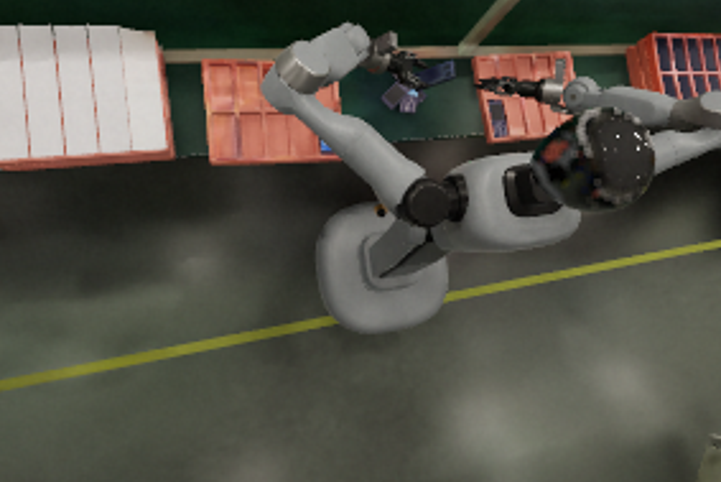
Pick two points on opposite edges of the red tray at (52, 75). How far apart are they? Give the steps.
Actual size ≈ 34.8 cm
Edges: (70, 25), (79, 160)
Size in the image = √((79 − 70)² + (160 − 25)²) = 135 px
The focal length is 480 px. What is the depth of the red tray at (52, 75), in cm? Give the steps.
Depth = focal length × actual size ÷ size in the image = 480 × 34.8 ÷ 135 = 123.7 cm
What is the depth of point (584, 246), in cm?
262.9
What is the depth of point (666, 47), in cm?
180.6
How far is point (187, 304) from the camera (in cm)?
202.5
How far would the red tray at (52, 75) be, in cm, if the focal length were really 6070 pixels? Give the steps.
Depth = focal length × actual size ÷ size in the image = 6070 × 34.8 ÷ 135 = 1564.7 cm
